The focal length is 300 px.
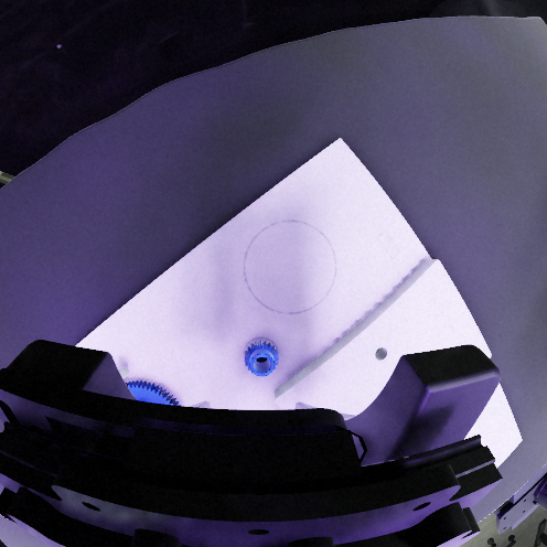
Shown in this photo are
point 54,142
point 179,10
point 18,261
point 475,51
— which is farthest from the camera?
point 54,142

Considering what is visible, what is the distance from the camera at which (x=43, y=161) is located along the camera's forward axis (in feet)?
0.609

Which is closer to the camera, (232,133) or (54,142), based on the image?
(232,133)

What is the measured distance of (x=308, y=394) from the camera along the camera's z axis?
18.8 centimetres

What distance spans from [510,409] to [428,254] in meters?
0.203

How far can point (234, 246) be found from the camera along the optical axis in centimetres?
19.5

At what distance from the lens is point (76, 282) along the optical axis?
0.640 ft

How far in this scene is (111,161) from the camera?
0.189 m

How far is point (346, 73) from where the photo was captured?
201 millimetres

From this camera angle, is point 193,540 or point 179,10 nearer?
point 193,540

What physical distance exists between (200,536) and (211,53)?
961 millimetres

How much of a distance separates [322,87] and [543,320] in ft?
1.057

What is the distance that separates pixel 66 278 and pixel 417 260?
0.880 feet

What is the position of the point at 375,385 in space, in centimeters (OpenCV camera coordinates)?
(7.1, 7.9, 19.2)

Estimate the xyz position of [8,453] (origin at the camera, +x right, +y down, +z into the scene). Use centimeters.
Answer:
(-4.0, 3.0, 2.7)

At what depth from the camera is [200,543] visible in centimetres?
2.8

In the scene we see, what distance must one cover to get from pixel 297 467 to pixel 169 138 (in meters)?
0.216

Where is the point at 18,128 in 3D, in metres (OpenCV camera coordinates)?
(-0.590, -0.316, 0.446)

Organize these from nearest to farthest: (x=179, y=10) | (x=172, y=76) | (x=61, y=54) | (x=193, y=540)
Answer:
(x=193, y=540) < (x=61, y=54) < (x=179, y=10) < (x=172, y=76)

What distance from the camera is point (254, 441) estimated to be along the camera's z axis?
0.035m

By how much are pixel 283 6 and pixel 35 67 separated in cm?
67.6

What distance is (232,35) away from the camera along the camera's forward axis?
661 millimetres

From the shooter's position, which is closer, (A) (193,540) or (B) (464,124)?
(A) (193,540)
